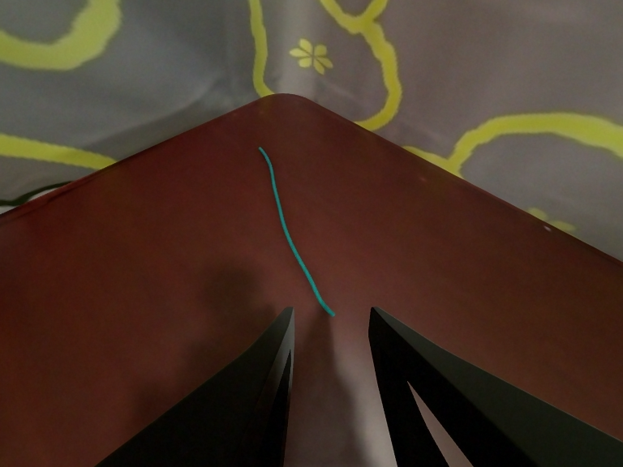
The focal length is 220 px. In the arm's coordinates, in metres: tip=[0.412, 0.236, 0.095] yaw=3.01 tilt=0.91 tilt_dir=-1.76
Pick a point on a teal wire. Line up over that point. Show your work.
Teal wire: pixel (311, 281)
Going straight down, the gripper lands at: (318, 338)
Error right in the picture ~ -0.005 m
Error up in the picture ~ 0.035 m
Picture right, in the arm's axes = (cos(yaw), sin(yaw)) = (cos(3.01), sin(3.01)) = (-0.991, 0.131)
Picture up, in the arm's axes = (-sin(yaw), cos(yaw)) = (-0.131, -0.991)
Move = error right * picture right + error up * picture up = -0.005 * (-0.991, 0.131) + 0.035 * (-0.131, -0.991) = (0.000, -0.035) m
New position = tip + move = (0.412, 0.236) + (0.000, -0.035) = (0.412, 0.201) m
Length of the move = sqrt(0.000**2 + (-0.035)**2) = 0.035 m
Already lined up (within 0.02 m)? 0.035 >= 0.02, so no
